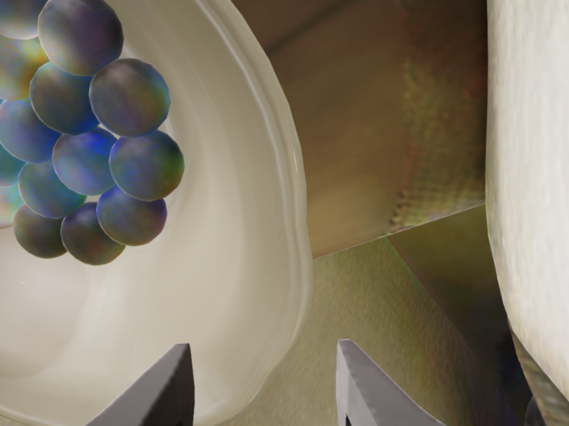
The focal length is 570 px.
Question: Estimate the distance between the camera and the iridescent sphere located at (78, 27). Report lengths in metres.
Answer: 0.152

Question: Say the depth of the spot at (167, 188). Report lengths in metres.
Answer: 0.175

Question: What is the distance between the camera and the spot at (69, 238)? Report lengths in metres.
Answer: 0.198

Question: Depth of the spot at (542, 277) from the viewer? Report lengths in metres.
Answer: 0.124

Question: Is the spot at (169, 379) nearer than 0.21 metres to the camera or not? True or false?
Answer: True.

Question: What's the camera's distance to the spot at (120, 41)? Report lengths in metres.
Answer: 0.161

